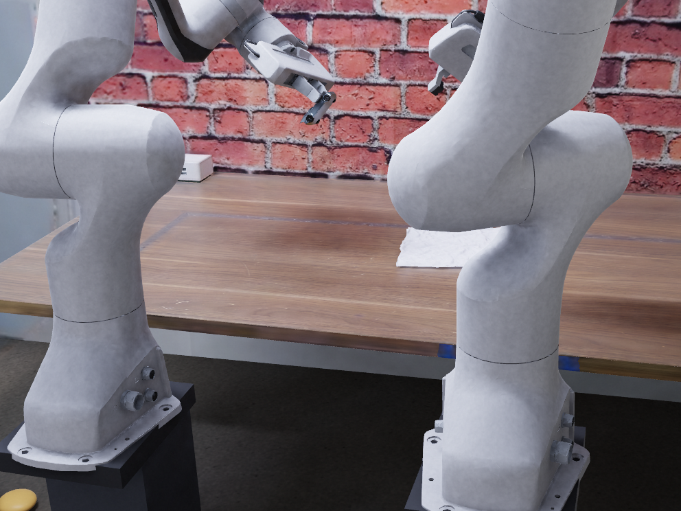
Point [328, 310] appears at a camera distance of 1.6 metres.
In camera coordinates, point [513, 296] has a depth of 1.0 metres.
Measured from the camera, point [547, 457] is 1.0 metres away.
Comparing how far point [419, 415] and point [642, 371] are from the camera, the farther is point [419, 415].
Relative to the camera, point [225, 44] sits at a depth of 2.2 metres.
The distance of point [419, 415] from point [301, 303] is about 1.4 metres.
